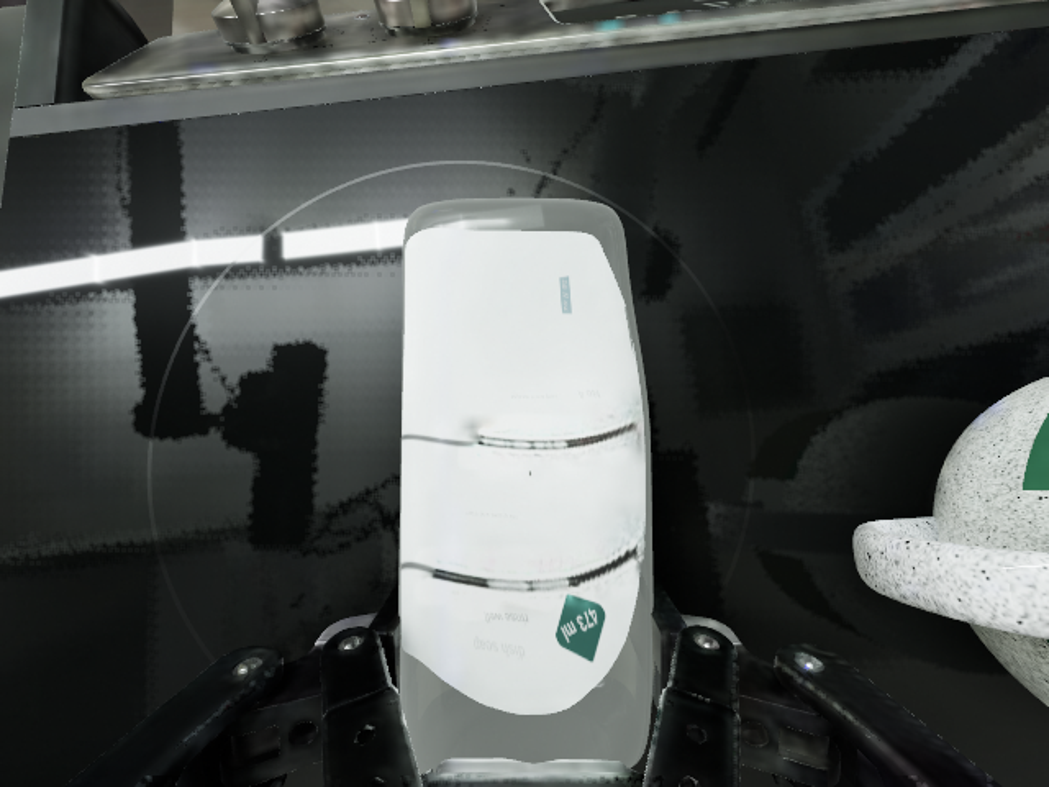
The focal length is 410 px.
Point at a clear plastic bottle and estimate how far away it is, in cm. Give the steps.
Pixel: (548, 358)
Opposite edges: (400, 487), (650, 483)
Apparent size = sqrt((650 - 400)^2 + (487 - 483)^2) = 250 px
Real size ≈ 6.5 cm
Distance from the camera = focal length * real size / apparent size = 410 * 6.5 / 250 = 10.7 cm
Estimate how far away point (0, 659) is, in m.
0.143
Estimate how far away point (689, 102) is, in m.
0.186
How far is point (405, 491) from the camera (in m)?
0.104
